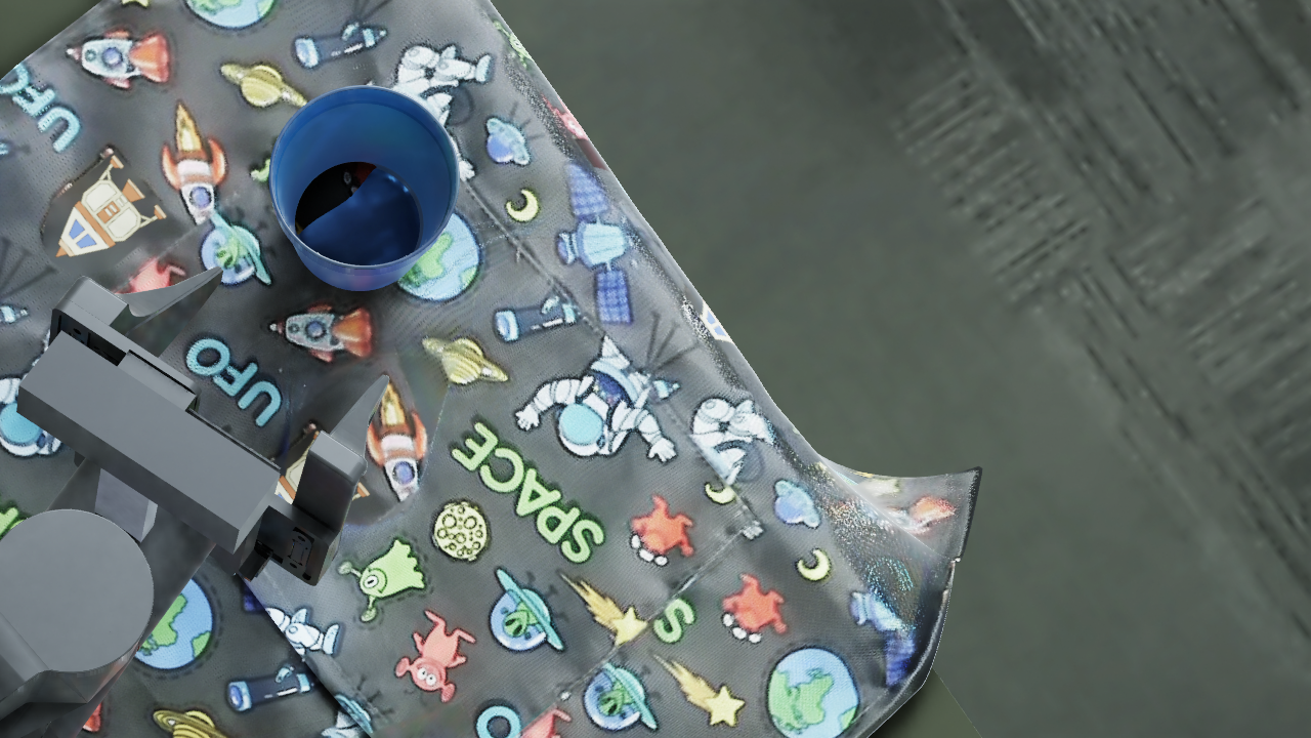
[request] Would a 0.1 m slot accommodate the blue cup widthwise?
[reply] Yes.
